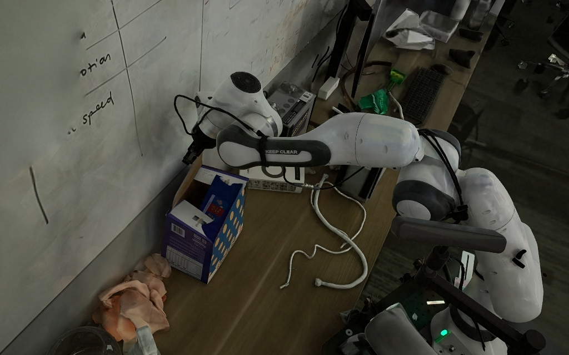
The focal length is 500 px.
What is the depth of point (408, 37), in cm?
256.0
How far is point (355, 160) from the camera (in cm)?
101.3
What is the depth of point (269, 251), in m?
1.64
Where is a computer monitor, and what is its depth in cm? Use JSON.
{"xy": [388, 14], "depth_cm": 223.3}
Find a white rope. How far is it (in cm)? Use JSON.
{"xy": [323, 219], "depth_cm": 174.1}
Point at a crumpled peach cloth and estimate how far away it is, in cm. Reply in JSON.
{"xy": [138, 304], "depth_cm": 133.6}
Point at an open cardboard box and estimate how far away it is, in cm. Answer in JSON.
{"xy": [188, 236], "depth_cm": 138.9}
